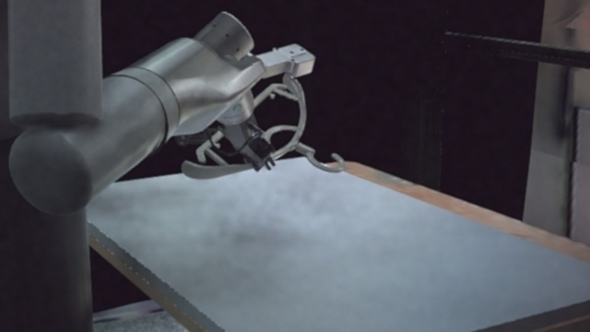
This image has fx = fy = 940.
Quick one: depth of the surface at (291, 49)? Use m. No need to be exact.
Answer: 1.3 m
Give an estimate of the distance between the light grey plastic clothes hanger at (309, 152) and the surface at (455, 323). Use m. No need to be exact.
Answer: 0.5 m
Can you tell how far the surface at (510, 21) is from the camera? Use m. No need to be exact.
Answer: 2.6 m
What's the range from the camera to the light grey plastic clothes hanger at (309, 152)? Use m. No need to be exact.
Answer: 1.4 m
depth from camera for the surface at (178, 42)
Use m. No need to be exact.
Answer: 1.0 m
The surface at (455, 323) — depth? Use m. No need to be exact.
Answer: 1.0 m
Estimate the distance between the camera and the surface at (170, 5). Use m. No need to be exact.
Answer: 2.4 m
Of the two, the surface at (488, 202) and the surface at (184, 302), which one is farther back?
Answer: The surface at (488, 202)
